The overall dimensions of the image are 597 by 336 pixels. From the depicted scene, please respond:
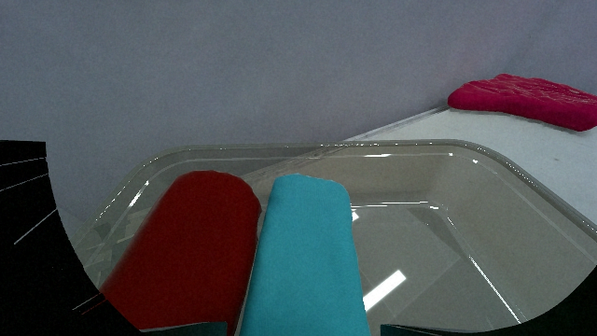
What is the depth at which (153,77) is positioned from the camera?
213 millimetres

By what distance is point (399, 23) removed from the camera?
1.079 feet

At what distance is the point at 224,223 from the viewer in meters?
0.178

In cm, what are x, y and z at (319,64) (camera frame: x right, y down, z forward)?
(3.5, -17.3, 30.4)

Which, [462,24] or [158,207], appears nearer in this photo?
[158,207]

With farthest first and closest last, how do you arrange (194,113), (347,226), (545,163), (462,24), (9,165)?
(462,24) > (545,163) > (194,113) > (347,226) > (9,165)

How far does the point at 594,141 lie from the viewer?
387 millimetres

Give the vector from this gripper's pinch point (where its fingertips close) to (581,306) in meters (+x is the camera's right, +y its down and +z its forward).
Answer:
(0.046, -0.056, -0.066)

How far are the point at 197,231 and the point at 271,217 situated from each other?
72 millimetres

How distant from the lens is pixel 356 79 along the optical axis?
0.363 meters

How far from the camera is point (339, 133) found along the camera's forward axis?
44.3 cm

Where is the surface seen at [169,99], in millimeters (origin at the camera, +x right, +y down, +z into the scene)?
(-166, -88, 234)

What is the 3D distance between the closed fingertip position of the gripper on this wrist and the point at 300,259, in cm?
7.6

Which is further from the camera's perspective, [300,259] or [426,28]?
[426,28]

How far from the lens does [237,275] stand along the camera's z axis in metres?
0.155

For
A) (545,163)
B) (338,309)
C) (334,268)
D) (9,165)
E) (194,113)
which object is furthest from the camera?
(545,163)

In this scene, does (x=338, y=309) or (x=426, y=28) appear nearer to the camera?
(x=338, y=309)

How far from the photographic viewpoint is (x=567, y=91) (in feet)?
1.537

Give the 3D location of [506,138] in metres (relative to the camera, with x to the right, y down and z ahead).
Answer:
(0.453, -0.064, 0.394)

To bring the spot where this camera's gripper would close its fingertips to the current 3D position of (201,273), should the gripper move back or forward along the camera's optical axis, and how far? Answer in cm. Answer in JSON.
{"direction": "forward", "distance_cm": 5.3}

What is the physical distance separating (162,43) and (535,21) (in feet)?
3.302

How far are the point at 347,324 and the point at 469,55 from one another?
71.3 centimetres

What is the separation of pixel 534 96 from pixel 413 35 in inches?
14.75

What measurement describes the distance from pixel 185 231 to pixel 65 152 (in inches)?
7.76

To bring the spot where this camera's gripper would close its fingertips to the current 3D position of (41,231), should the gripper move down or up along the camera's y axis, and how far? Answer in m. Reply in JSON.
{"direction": "up", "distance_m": 0.075}

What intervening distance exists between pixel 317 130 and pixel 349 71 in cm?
12.6

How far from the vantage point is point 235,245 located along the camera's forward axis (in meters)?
0.168
